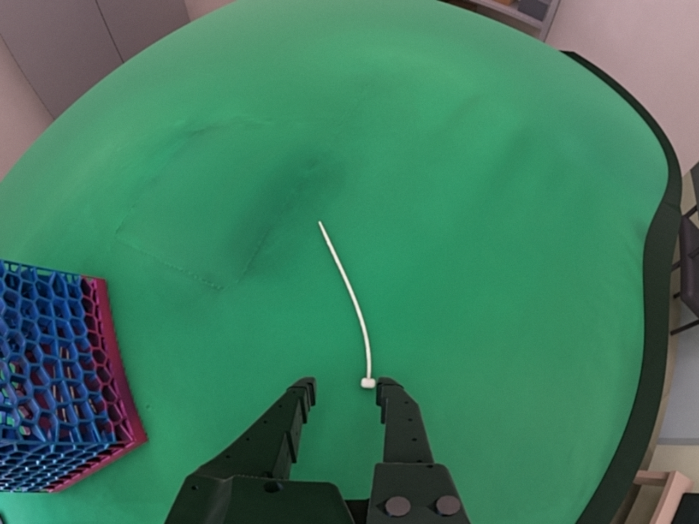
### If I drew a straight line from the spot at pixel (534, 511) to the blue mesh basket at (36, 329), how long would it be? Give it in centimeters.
Around 33.1cm.

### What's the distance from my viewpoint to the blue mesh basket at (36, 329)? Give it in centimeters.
11.6cm.

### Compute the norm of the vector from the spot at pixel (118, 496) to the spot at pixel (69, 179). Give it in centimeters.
About 34.7cm.

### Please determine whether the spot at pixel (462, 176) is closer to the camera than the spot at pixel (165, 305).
No

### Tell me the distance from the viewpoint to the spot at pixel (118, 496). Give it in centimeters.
Estimated at 13.5cm.

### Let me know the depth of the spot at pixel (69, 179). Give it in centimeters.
It's 26.3cm away.

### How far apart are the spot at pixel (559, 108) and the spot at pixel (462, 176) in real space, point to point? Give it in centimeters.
I get 23.0cm.

